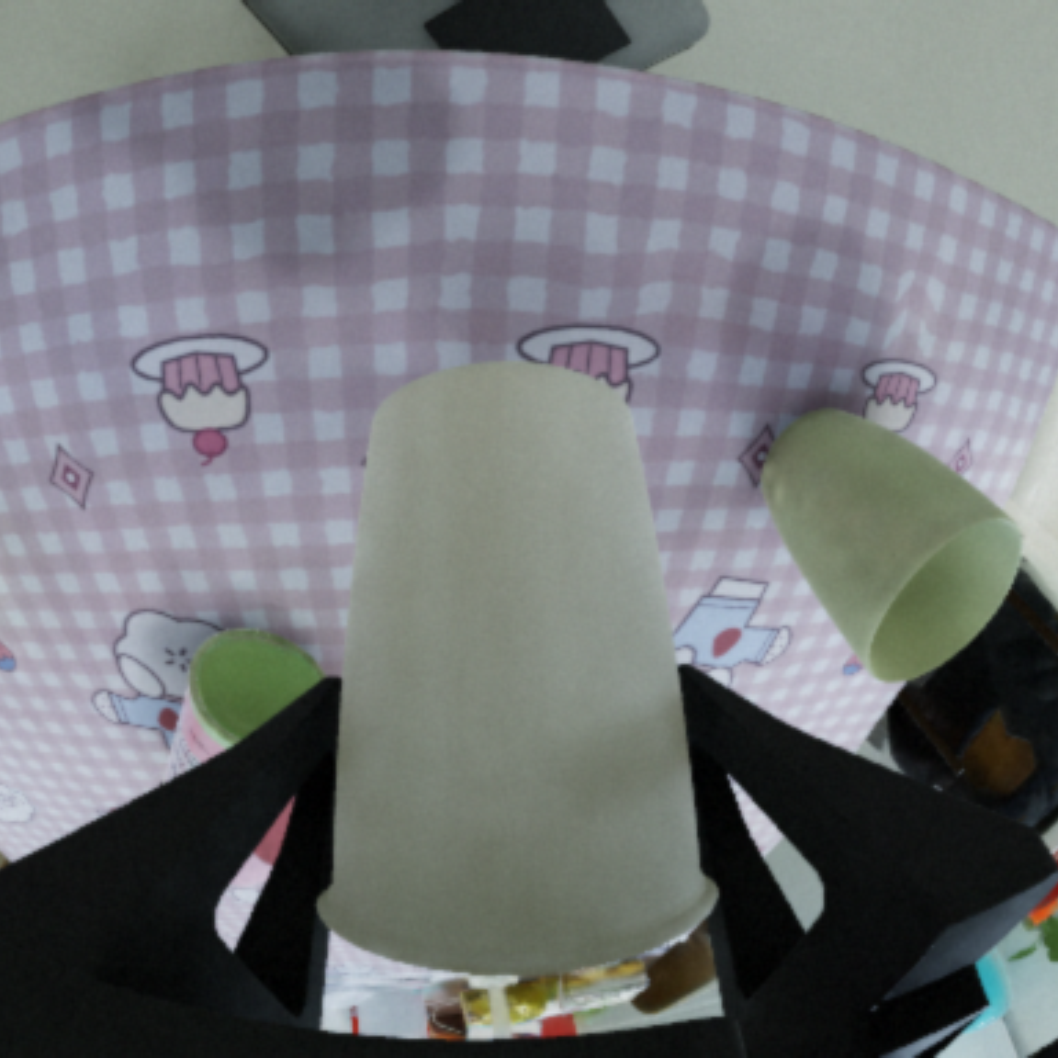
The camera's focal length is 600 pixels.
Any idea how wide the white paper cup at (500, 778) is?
5.3 centimetres
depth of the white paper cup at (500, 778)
7.1 centimetres
